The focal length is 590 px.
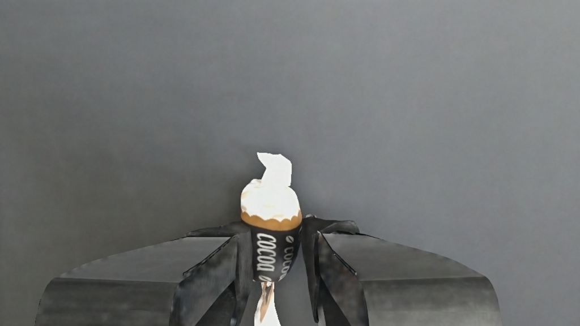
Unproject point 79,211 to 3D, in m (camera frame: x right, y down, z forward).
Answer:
(-0.064, 0.015, 0.178)

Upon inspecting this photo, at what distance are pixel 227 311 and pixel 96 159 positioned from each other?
6.9 cm

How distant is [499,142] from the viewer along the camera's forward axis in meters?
0.169

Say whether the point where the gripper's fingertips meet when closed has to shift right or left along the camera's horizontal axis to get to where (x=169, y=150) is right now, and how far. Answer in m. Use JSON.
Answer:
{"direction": "left", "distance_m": 0.030}

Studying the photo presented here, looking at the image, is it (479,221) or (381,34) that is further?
(479,221)

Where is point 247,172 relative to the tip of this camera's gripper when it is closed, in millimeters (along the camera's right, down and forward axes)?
(-8, -14, 13)

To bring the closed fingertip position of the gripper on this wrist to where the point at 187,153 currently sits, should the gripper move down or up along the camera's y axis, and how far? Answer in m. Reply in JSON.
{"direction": "up", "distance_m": 0.020}

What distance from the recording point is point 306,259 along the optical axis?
0.151m

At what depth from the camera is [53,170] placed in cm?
17.3

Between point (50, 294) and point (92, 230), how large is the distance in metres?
0.100

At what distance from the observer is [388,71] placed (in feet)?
0.528

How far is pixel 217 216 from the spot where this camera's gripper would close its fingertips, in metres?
0.025

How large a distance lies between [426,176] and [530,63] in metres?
0.042

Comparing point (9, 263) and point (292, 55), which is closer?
point (292, 55)

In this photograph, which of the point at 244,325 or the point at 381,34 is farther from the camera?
the point at 244,325

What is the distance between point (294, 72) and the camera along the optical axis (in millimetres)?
161

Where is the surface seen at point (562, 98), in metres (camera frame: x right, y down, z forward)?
(0.076, -0.018, 0.164)

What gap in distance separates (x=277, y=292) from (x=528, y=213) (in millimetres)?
81

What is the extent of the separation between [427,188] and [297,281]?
5.1 centimetres

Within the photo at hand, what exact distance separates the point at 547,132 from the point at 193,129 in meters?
0.101

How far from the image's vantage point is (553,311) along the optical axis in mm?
191

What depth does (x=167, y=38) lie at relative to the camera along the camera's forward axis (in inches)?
6.22

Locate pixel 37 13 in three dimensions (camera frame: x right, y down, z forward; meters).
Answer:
(-0.067, -0.040, 0.156)

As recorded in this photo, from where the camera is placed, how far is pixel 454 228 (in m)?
0.179

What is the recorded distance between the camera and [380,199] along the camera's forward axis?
176mm
